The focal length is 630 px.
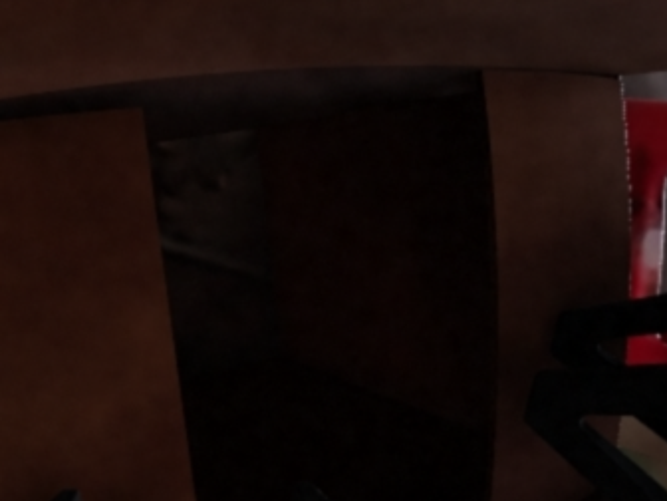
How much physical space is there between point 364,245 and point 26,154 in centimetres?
25.3

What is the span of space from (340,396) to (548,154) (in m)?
0.21

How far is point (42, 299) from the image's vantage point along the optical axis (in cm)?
10.4

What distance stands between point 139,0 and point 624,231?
20.4 cm

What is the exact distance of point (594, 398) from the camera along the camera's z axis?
14.2cm

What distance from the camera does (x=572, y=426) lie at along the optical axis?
0.481 feet

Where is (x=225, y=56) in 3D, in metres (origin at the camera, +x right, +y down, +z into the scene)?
(-0.016, -0.031, 0.096)

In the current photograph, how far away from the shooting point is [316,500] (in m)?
0.10

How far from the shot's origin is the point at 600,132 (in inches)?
7.98

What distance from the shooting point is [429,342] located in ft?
1.03

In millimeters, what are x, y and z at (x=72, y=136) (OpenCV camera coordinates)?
(-47, -22, 107)

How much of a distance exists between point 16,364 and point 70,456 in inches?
0.86

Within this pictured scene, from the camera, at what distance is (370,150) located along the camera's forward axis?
1.069ft

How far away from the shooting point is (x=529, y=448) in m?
0.19

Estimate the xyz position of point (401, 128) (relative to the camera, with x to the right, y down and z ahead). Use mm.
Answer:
(34, -59, 304)

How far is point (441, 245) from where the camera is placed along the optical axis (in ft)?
0.97

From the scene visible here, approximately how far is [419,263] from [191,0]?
0.26 meters
